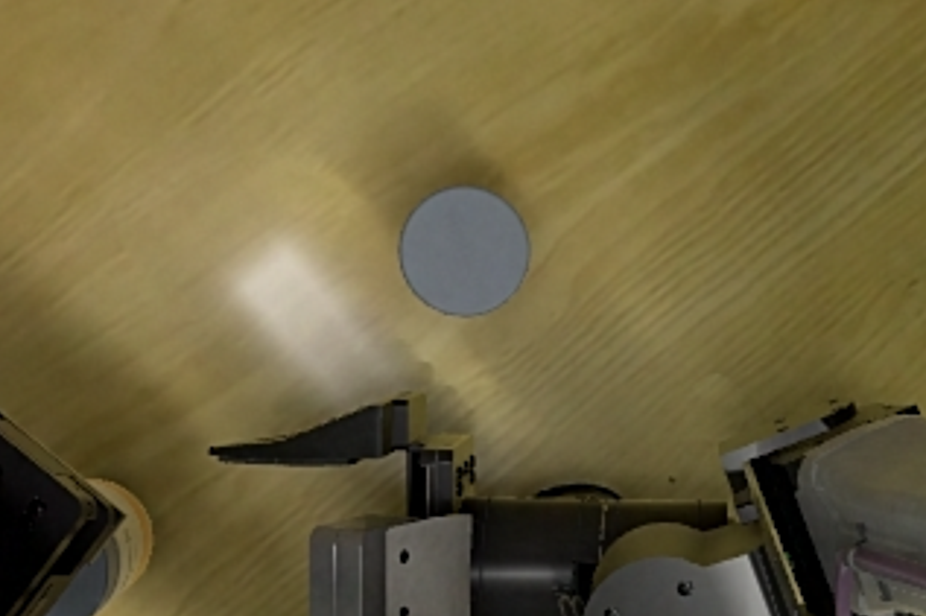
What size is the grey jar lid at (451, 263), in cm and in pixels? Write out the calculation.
Actual size ≈ 5.0 cm
Opposite edges: (418, 297), (511, 204)
Size in the image = √((511 - 418)² + (297 - 204)²) = 132 px
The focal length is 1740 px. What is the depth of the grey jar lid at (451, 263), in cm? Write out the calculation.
Depth = focal length × actual size / size in the image = 1740 × 5.0 / 132 = 65.9 cm
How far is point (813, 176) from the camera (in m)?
0.767
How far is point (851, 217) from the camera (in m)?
0.769
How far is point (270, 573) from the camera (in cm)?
76.2
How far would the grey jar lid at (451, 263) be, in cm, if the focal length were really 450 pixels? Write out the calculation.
Depth = focal length × actual size / size in the image = 450 × 5.0 / 132 = 17.0 cm
